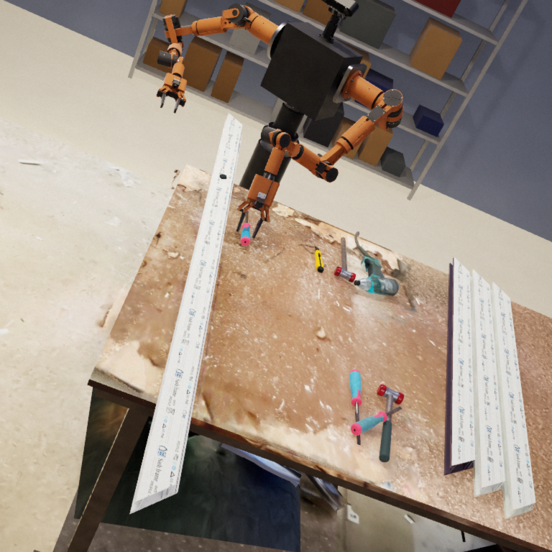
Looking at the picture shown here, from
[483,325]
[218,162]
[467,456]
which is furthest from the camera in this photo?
[218,162]

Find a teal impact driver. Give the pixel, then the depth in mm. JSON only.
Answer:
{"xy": [374, 280], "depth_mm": 2528}

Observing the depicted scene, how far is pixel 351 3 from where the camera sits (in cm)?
275.8

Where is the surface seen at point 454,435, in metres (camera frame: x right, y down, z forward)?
(0.484, 0.431, 2.032)

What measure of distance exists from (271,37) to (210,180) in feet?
2.128

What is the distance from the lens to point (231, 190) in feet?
9.003

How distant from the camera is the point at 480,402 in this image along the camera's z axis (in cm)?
221.9

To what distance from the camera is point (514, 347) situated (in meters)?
2.589

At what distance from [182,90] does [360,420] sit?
5.061 ft

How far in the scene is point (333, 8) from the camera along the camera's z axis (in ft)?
9.210

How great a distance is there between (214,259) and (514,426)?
1010 mm

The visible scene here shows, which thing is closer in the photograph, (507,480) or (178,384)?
(178,384)

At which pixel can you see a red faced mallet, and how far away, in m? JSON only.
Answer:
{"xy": [347, 275], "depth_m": 2.547}

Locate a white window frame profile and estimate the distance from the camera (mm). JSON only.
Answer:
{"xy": [154, 479], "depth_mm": 1495}

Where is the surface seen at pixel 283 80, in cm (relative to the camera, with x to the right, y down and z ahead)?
(3.0, -76.5, 294.2)

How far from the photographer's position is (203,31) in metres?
3.172

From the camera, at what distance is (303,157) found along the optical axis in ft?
8.376

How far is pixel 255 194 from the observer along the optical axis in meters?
2.459

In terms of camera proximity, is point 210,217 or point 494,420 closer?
point 494,420

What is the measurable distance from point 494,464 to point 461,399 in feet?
0.780
